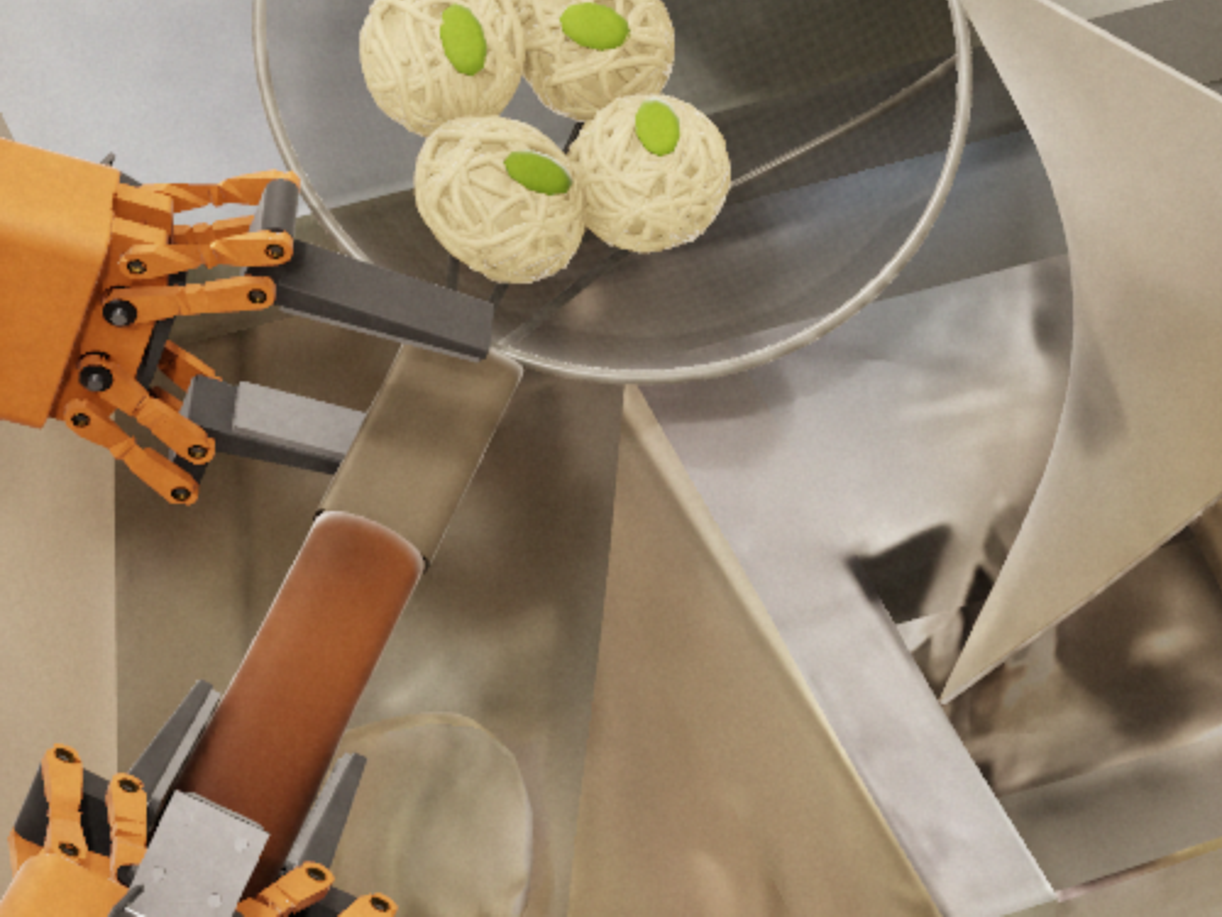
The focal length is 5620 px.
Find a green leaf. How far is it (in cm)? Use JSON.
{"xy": [582, 20], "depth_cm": 180.4}
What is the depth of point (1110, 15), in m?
1.988
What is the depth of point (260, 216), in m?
1.663
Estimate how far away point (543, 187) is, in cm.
176.8
